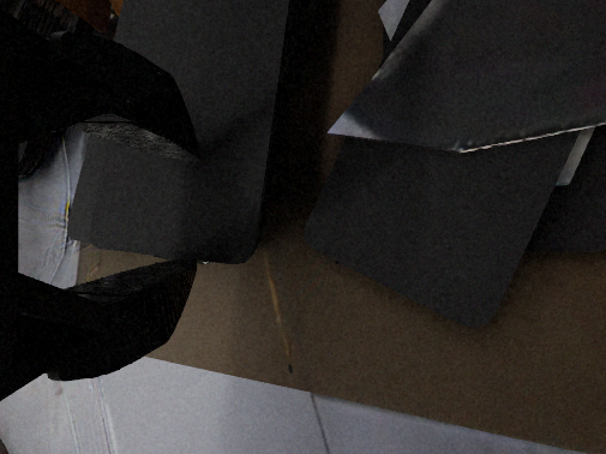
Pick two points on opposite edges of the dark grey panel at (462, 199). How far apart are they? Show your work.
Real size ~ 11.3 cm
Edge pixels: (343, 144), (532, 232)
Apparent size = sqrt((532 - 343)**2 + (232 - 144)**2) = 208 px
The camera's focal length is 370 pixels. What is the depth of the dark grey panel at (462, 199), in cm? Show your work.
Distance = focal length * real size / apparent size = 370 * 11.3 / 208 = 20.1 cm
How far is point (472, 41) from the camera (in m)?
0.20
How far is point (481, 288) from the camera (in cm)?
18.5
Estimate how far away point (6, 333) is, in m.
0.07
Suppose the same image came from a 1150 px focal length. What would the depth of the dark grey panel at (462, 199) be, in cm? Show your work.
Distance = focal length * real size / apparent size = 1150 * 11.3 / 208 = 62.5 cm
